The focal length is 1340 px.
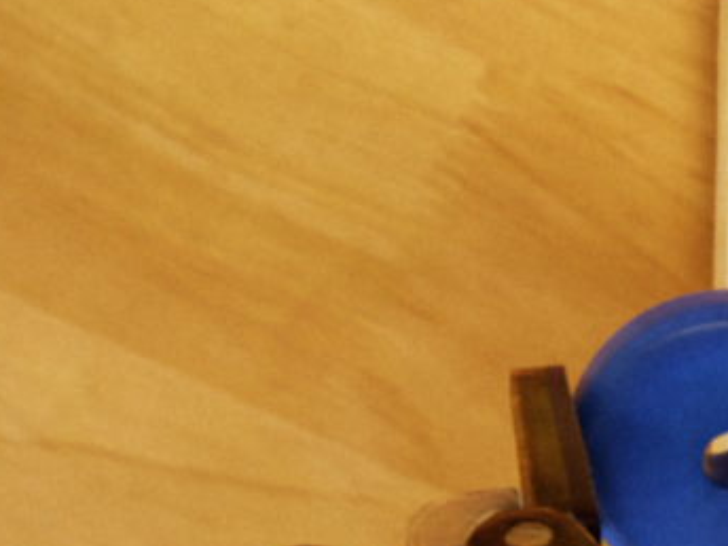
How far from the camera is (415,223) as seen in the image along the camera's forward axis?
0.239 meters

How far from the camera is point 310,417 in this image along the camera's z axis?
0.252m

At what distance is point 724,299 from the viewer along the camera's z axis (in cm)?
15.6

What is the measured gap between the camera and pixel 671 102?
0.756 feet

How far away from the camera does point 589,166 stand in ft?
0.770

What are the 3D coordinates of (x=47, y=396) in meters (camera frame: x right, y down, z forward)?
(-0.058, 0.023, 0.253)

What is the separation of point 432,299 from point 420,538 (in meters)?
0.114

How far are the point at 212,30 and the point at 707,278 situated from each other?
0.323ft

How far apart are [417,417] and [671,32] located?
0.084 metres

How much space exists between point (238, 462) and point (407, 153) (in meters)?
0.068

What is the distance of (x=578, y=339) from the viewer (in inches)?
9.67

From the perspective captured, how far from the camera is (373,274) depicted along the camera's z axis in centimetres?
24.3

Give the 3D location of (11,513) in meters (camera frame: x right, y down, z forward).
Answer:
(-0.067, 0.045, 0.261)

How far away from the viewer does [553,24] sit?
227 millimetres

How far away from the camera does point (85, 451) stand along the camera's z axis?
0.256 m

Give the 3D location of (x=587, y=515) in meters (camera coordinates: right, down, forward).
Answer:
(0.021, 0.023, 0.128)
